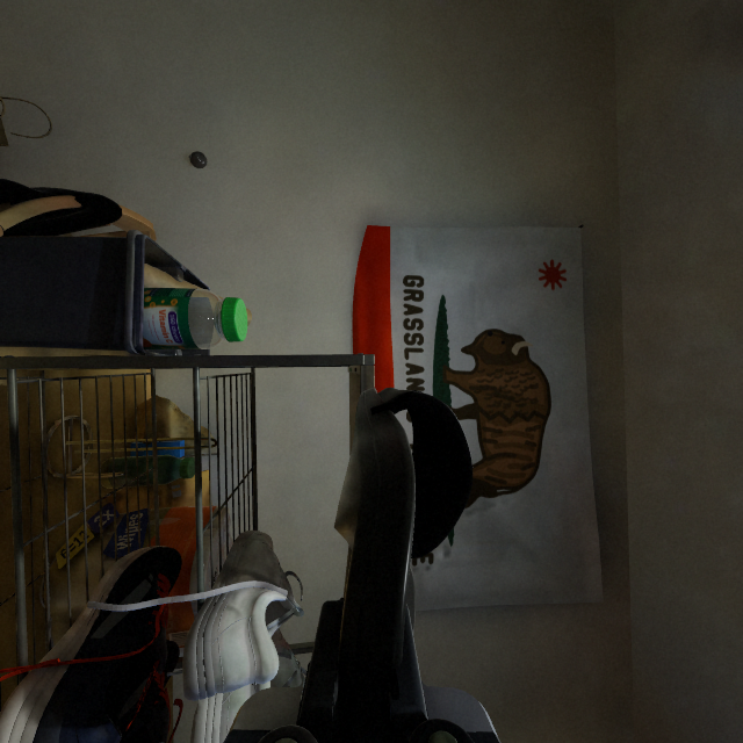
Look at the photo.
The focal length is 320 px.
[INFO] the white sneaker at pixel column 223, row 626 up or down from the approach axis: down
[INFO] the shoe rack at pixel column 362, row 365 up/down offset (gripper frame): 0.123 metres up
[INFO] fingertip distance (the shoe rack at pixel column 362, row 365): 0.317 metres
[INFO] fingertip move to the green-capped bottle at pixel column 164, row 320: 0.247 metres to the left, 0.173 metres up and 0.267 metres forward
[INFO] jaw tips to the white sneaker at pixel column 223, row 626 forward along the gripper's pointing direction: 0.276 metres
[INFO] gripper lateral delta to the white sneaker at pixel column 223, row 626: 0.161 metres to the left
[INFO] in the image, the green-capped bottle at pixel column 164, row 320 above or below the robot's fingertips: above
